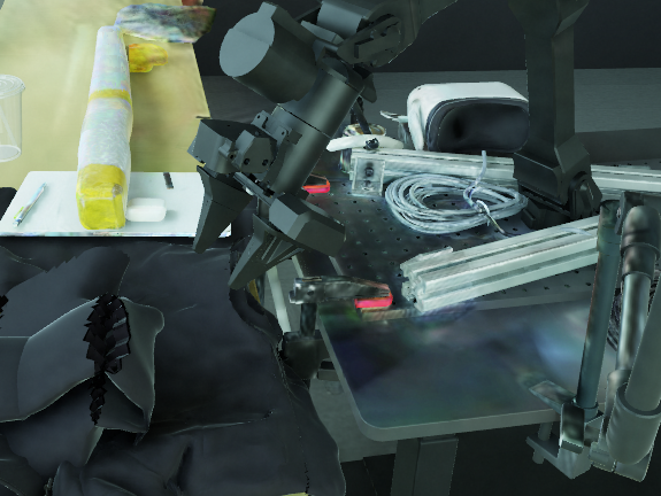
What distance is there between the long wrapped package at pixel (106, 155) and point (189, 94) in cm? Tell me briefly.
roughly 47.7 cm

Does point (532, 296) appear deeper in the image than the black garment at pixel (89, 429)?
Yes.

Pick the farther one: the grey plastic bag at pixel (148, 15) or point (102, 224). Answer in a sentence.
The grey plastic bag at pixel (148, 15) is further away.

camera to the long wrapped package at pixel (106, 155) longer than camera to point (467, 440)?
No.

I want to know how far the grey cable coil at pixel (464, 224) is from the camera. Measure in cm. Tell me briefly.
About 103.3 cm.

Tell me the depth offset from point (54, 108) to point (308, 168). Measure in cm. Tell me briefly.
-72.6 cm, approximately.

